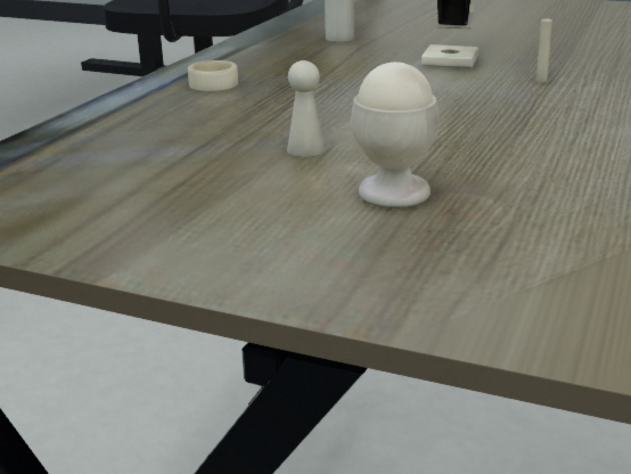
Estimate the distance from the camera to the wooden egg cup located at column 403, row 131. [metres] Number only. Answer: 0.451
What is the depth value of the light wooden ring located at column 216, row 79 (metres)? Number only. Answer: 0.688
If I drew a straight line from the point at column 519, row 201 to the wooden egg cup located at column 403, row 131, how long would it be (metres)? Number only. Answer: 0.083
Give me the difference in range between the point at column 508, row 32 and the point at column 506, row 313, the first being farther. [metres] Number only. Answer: 0.491
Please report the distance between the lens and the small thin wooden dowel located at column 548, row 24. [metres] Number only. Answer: 0.675
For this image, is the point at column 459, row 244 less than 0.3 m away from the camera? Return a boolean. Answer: false
